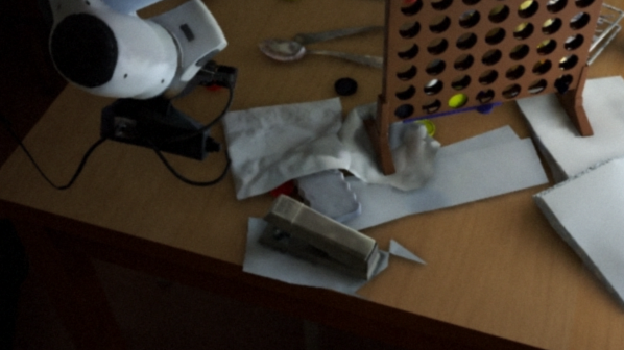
the dark disc at (342, 84) ↔ the brown game rack at (580, 50) distance	12 inches
distance from camera to the dark disc at (342, 84)	43 inches
viewer distance to the stapler at (322, 245)	35 inches
the brown game rack at (580, 50) observed depth	38 inches
estimated 3D distance, the crumpled white paper at (422, 146) to the stapler at (322, 245)	8 inches
distance camera to the surface at (521, 28)	42 inches
